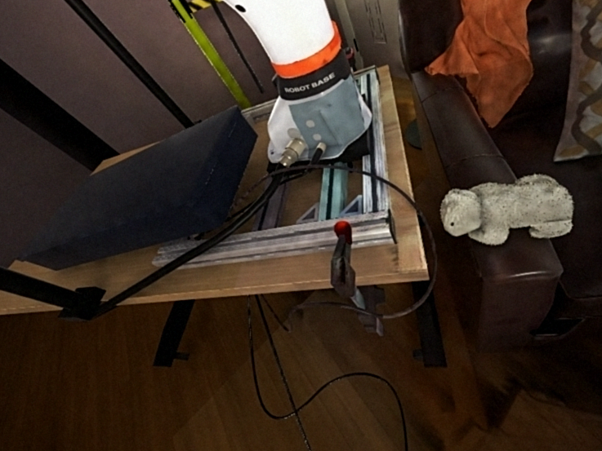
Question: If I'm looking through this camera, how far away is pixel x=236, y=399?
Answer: It's about 117.1 cm away.

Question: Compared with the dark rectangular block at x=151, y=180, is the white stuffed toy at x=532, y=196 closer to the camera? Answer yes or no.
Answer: yes

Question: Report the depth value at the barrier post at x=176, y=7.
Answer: 132.5 cm.

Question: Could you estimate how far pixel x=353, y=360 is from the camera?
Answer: It's 102.8 cm away.

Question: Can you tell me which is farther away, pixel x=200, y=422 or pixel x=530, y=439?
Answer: Pixel x=200, y=422, by depth.

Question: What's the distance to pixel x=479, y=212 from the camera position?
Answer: About 36.9 cm from the camera.

